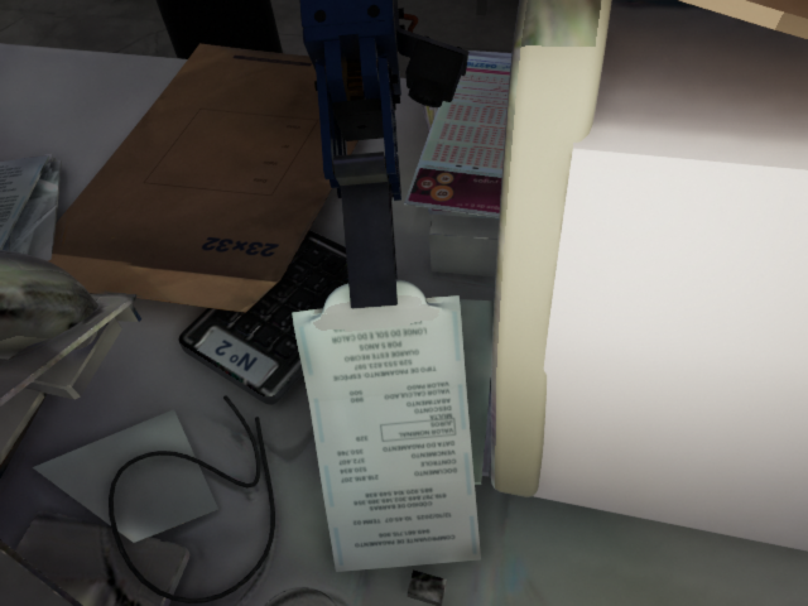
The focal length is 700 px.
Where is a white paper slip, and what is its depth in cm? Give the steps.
Position in the image: (369, 458)
Endpoints: (313, 430), (468, 417)
Size in the image = √((468 − 313)² + (430 − 417)²) = 156 px
True size ≈ 8.1 cm
Depth = focal length × true size / size in the image = 700 × 8.1 / 156 = 36.3 cm
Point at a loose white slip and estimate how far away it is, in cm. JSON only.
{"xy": [145, 493], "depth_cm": 44.4}
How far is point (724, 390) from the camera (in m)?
0.264
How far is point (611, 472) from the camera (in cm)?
33.9
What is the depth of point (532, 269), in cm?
24.6
